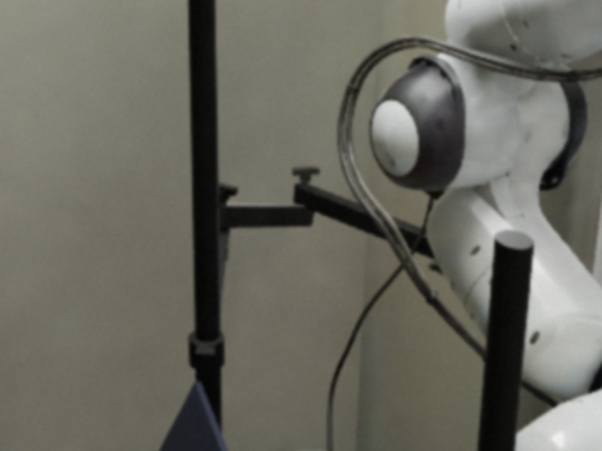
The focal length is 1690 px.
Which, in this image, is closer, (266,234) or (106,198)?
(106,198)

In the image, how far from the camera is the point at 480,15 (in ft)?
4.764

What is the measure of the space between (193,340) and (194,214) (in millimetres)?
130

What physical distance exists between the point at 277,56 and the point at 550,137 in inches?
37.82

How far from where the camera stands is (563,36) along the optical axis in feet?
4.596

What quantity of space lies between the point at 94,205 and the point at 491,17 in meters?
1.060

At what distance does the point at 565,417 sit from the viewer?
54.88 inches

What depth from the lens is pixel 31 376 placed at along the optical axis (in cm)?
244.0

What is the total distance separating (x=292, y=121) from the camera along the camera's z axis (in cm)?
250.7

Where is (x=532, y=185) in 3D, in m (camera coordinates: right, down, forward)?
(0.213, -0.036, 1.558)

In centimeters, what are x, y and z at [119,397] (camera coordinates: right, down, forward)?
(-27.3, 25.9, 253.5)

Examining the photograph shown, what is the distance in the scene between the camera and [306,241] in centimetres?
260.6

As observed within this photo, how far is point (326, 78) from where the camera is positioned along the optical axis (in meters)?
2.510

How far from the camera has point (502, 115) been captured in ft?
4.929

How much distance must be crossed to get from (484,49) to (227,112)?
1.011 meters

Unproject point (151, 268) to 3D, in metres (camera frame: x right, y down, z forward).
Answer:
(-0.219, 0.063, 2.477)

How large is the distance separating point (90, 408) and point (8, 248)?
31.1 cm

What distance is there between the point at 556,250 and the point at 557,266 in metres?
0.020

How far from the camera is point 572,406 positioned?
1408mm
